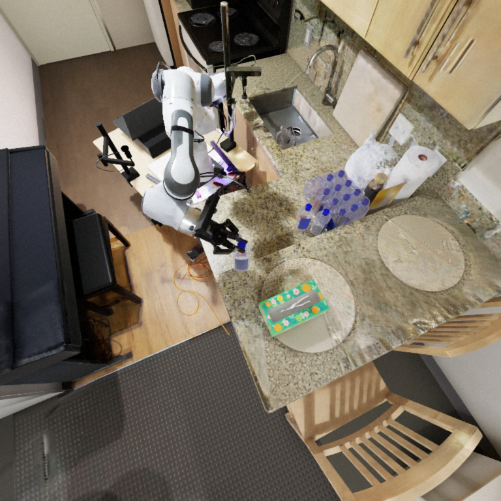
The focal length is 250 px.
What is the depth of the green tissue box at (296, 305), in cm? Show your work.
Physical size: about 23.3 cm
Opposite edges: (264, 320), (321, 294)
Size in pixels = sqrt((321 - 264)^2 + (320 - 294)^2) = 63 px
Depth = focal length * physical size / size in pixels = 250 * 23.3 / 63 = 92.5 cm
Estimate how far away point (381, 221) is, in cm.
117.0
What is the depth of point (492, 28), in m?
0.635
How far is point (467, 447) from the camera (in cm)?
73.0
